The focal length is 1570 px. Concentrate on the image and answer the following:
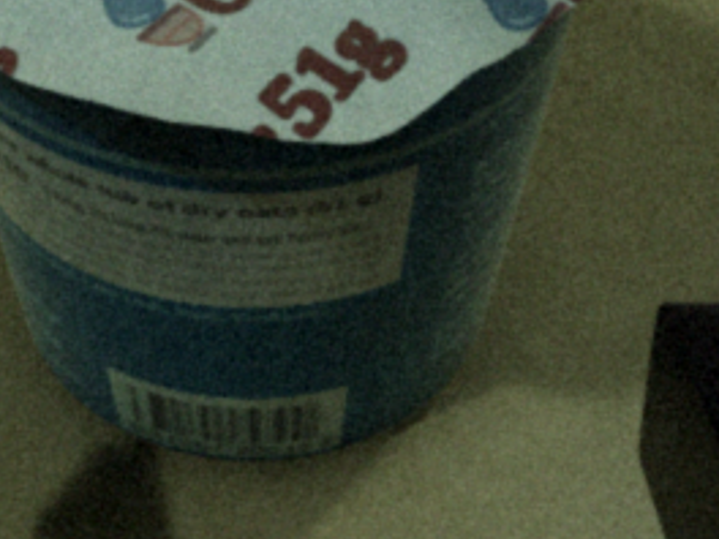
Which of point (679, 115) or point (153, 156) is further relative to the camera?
point (679, 115)

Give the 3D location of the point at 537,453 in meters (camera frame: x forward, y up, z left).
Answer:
(0.227, -0.026, -0.025)

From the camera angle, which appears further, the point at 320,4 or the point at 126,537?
the point at 126,537

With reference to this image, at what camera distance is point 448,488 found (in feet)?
0.731

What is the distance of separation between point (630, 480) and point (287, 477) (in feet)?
0.159

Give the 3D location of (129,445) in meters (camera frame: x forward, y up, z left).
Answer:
(0.225, -0.025, 0.033)

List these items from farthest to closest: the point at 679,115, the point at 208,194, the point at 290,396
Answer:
1. the point at 679,115
2. the point at 290,396
3. the point at 208,194

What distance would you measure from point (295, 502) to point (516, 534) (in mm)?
31

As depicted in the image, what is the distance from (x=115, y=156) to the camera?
6.75 inches

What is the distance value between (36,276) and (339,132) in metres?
0.069

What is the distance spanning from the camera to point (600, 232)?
25.6cm

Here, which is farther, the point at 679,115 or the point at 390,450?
the point at 679,115

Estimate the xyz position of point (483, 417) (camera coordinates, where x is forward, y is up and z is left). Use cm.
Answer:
(23.1, -2.2, -1.8)

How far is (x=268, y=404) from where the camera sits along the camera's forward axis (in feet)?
0.688

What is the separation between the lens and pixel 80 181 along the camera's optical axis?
0.584 ft

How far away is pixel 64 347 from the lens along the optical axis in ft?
0.709

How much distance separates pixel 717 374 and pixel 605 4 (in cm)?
14.6

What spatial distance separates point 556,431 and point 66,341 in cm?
7.2

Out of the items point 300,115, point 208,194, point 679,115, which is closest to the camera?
point 300,115

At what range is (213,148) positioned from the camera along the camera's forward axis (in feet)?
0.549

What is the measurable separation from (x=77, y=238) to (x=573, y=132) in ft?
0.360

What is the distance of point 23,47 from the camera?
15.6 cm

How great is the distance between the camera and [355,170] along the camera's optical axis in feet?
0.569
